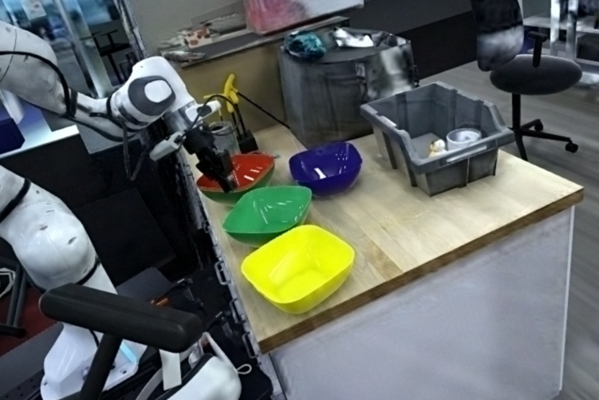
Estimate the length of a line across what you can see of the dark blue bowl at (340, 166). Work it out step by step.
Physical size ≈ 19.4 cm
Edge pixels: (293, 178), (361, 161)
Apparent size = √((361 - 293)² + (178 - 161)²) = 70 px
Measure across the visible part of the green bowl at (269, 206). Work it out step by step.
Physical size ≈ 23.6 cm
Edge pixels: (227, 233), (311, 190)
Apparent size = √((311 - 227)² + (233 - 190)²) = 94 px
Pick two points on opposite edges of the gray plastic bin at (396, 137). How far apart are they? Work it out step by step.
Physical size ≈ 33.3 cm
Edge pixels: (383, 156), (500, 115)
Apparent size = √((500 - 383)² + (156 - 115)²) = 124 px
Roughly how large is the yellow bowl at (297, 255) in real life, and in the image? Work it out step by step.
Physical size ≈ 19.1 cm
Edge pixels: (262, 295), (338, 238)
Apparent size = √((338 - 262)² + (295 - 238)²) = 95 px
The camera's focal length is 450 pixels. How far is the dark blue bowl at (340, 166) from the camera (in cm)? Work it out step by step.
Distance from the camera = focal length × physical size / apparent size = 450 × 19.4 / 70 = 124.7 cm
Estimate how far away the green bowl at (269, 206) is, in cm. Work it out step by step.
Distance from the camera = focal length × physical size / apparent size = 450 × 23.6 / 94 = 113.0 cm
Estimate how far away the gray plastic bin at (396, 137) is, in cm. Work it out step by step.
Distance from the camera = focal length × physical size / apparent size = 450 × 33.3 / 124 = 120.8 cm
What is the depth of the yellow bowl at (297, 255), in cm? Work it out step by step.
Distance from the camera = focal length × physical size / apparent size = 450 × 19.1 / 95 = 90.5 cm
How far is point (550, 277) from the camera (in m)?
1.18
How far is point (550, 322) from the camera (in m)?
1.26
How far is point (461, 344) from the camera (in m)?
1.14
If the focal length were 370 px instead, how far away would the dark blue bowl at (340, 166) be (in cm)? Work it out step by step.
Distance from the camera = focal length × physical size / apparent size = 370 × 19.4 / 70 = 102.5 cm
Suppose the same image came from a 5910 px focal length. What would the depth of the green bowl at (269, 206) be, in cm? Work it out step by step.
Distance from the camera = focal length × physical size / apparent size = 5910 × 23.6 / 94 = 1483.8 cm
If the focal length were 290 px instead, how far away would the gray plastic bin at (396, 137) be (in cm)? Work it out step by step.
Distance from the camera = focal length × physical size / apparent size = 290 × 33.3 / 124 = 77.9 cm
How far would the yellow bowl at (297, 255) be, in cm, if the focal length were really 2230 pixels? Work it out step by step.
Distance from the camera = focal length × physical size / apparent size = 2230 × 19.1 / 95 = 448.3 cm
